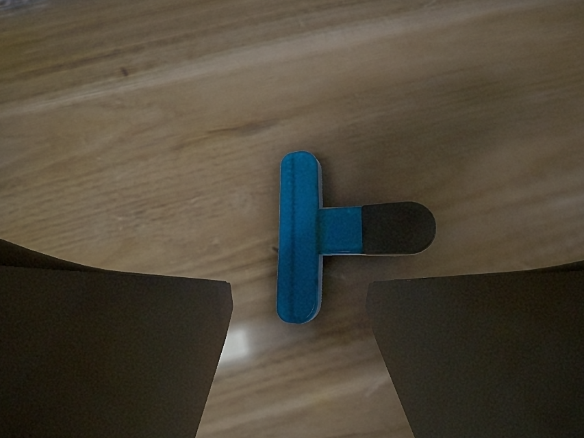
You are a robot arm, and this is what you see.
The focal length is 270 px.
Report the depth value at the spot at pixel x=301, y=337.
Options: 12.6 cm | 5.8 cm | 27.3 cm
12.6 cm
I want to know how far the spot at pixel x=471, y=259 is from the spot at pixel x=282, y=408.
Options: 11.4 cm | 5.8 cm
11.4 cm
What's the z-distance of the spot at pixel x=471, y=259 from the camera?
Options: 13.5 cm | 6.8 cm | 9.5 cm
13.5 cm
